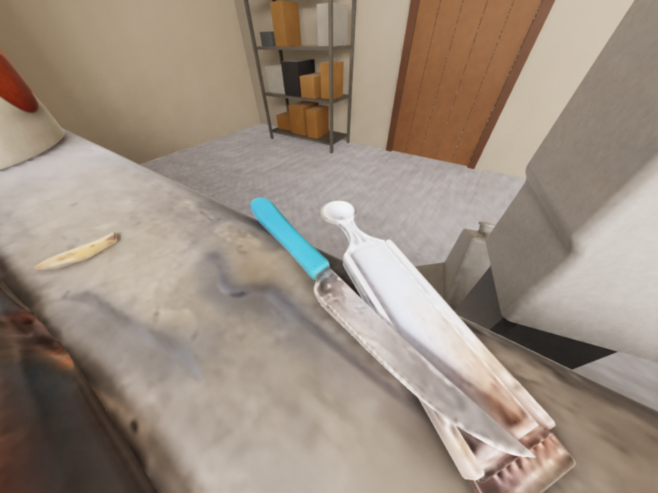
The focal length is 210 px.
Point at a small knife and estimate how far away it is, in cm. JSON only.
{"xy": [438, 387], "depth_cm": 7.9}
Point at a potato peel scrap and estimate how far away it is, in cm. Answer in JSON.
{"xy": [58, 260], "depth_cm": 14.3}
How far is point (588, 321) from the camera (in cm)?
21.9
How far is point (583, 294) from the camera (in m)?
0.20
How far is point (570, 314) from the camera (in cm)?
22.1
